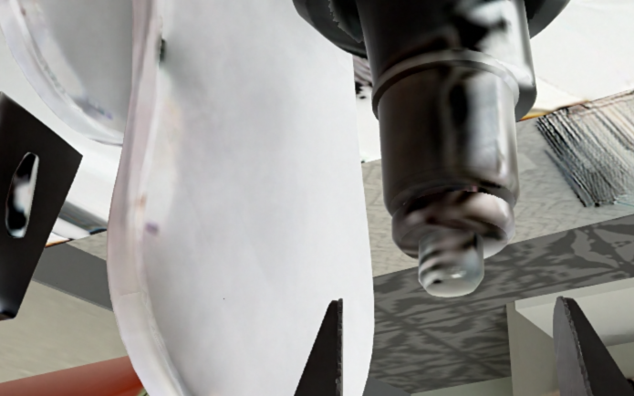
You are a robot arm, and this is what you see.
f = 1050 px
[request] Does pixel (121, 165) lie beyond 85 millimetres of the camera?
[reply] yep
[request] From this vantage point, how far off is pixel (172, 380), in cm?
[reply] 13.5 centimetres
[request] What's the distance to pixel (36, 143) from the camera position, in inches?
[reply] 7.2 inches
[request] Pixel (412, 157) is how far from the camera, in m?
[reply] 0.131 metres
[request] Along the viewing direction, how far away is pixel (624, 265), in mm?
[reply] 1678 millimetres
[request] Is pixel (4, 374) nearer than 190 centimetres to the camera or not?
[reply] yep
